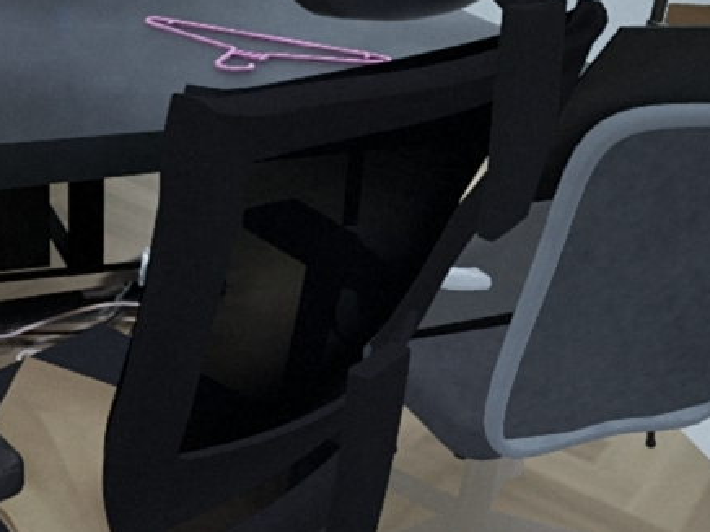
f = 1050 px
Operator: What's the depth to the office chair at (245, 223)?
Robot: 67.8 centimeters.
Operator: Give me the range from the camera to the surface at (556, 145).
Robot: 107.9 centimeters.
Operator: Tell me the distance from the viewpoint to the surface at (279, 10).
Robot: 181.4 centimeters.
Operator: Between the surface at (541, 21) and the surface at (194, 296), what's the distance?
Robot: 28.7 centimeters.
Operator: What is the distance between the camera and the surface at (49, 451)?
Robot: 98.9 centimeters.
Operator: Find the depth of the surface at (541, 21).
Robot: 69.8 centimeters.
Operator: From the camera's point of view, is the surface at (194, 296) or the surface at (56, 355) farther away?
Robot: The surface at (56, 355).
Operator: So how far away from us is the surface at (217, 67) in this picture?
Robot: 145.8 centimeters.
